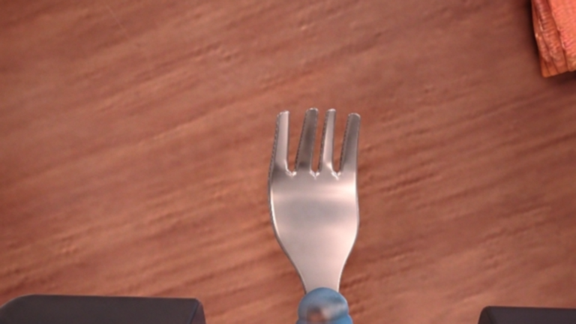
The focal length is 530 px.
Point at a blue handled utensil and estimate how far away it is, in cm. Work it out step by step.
Location: (328, 219)
Endpoints: (270, 215), (359, 216)
Apparent size = sqrt((359 - 270)^2 + (216 - 215)^2) = 89 px
Physical size ≈ 2.6 cm
Depth = focal length * physical size / apparent size = 530 * 2.6 / 89 = 15.5 cm
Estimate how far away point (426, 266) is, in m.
0.200
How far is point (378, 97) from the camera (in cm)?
19.9
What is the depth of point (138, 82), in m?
0.202
